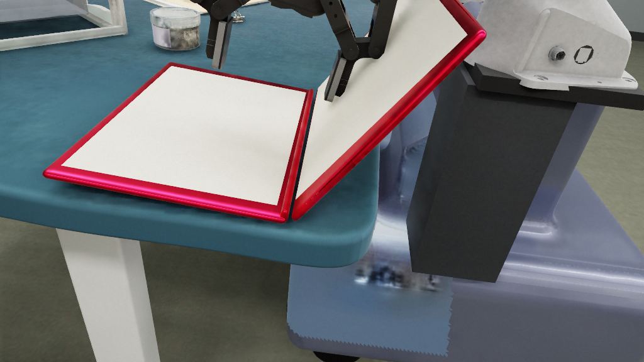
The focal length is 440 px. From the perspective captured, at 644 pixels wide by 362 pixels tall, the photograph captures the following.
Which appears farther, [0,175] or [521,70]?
[521,70]

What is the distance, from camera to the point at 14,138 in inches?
13.43

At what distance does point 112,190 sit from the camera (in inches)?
11.02

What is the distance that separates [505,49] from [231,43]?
13.85 inches

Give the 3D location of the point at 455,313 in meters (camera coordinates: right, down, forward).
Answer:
(0.245, 0.242, 0.804)

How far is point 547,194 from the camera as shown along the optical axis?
863mm

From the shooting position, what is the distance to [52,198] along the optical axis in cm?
28.9

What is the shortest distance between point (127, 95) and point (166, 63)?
3.88 inches

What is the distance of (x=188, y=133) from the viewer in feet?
1.139

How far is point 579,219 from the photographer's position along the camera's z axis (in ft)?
3.131

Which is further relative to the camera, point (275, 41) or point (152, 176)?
point (275, 41)

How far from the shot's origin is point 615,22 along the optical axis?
0.523 meters

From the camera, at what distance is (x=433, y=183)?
0.672m

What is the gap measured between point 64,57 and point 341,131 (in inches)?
14.67

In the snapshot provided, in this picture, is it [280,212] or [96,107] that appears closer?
[280,212]

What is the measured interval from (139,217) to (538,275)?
0.714 m

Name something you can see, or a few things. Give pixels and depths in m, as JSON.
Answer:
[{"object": "red certificate folder", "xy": [216, 119], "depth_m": 0.375}]

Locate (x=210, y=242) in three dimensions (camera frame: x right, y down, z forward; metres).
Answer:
(-0.074, 0.041, 0.293)
